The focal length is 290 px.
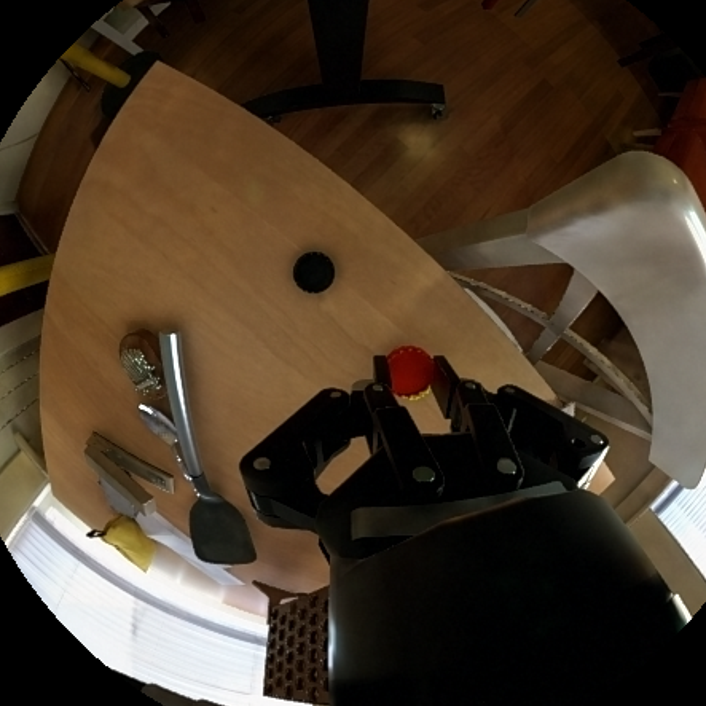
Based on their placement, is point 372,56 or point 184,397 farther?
point 372,56

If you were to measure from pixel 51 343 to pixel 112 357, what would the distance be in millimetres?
133

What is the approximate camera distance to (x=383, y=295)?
22.5 cm

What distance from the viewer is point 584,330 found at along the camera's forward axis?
1.032 m

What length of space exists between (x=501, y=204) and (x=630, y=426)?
0.869 m

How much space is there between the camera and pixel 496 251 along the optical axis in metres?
0.204

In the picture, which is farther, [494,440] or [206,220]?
[206,220]

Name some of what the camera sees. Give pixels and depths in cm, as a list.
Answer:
- white chair (651, 203): 4.8 cm
- spatula (207, 528): 31.3 cm
- paper strip (206, 568): 41.8 cm
- brown rounded gadget (136, 359): 21.9 cm
- stapler (131, 491): 25.6 cm
- yellow pouch (125, 534): 32.0 cm

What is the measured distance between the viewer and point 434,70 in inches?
25.19

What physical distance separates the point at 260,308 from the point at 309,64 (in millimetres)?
1025

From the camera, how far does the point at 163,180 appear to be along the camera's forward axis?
18.1 cm

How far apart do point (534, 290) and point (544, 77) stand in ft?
3.095

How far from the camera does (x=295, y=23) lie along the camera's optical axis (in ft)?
1.782

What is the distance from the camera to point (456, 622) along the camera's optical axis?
25 millimetres

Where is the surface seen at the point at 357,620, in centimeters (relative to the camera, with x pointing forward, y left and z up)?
(3.5, 0.0, -4.6)

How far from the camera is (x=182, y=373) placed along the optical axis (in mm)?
234

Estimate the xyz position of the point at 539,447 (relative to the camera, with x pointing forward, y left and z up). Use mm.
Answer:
(107, -82, -43)

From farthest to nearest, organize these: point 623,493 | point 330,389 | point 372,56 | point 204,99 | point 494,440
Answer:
point 623,493 → point 372,56 → point 204,99 → point 330,389 → point 494,440
